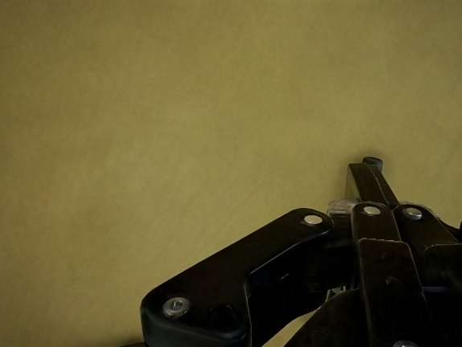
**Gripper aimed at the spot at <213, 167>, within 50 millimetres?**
No

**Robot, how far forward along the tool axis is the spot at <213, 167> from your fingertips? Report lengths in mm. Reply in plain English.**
The forward distance from the fingertips along the approach axis to the spot at <213, 167> is 102 millimetres.

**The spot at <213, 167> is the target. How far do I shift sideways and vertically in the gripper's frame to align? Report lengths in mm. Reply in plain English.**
The alignment correction needed for the spot at <213, 167> in gripper coordinates is 74 millimetres to the left and 36 millimetres down.

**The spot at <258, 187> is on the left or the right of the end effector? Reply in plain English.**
In the photo, the spot at <258, 187> is found to the left of the gripper.

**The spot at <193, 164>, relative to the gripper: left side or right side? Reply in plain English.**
To bring the tool in line with the spot at <193, 164>, nudge it left.

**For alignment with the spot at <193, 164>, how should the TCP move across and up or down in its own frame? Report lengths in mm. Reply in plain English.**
The sideways and vertical offset from the gripper's axis to the spot at <193, 164> is 87 millimetres to the left and 34 millimetres down.

